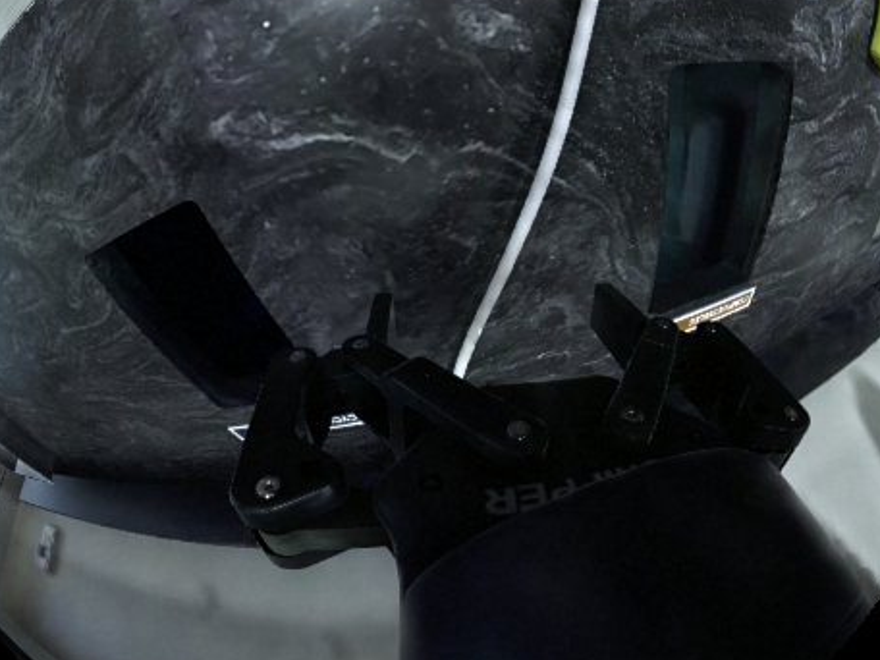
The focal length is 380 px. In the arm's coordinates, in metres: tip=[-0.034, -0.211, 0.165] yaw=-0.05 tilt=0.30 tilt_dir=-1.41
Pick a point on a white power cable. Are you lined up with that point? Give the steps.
White power cable: at (520, 234)
Going straight down, the gripper lands at: (461, 209)
Offset right in the image ≈ 0.029 m
Offset up in the image ≈ -0.002 m
Image right, in the arm's axes = (cos(yaw), sin(yaw)) = (cos(-0.05), sin(-0.05)) = (0.999, -0.050)
Image up, in the arm's axes = (-sin(yaw), cos(yaw)) = (0.050, 0.999)
Move = offset right * image right + offset up * image up = 0.029 * (0.999, -0.050) + (-0.002) * (0.050, 0.999) = (0.029, -0.003) m
Target = tip + move = (-0.034, -0.211) + (0.029, -0.003) = (-0.005, -0.214) m
Length of the move = sqrt(0.029^2 + (-0.003)^2) = 0.029 m
Lined up (within 0.02 m)? 0.029 >= 0.02, so no
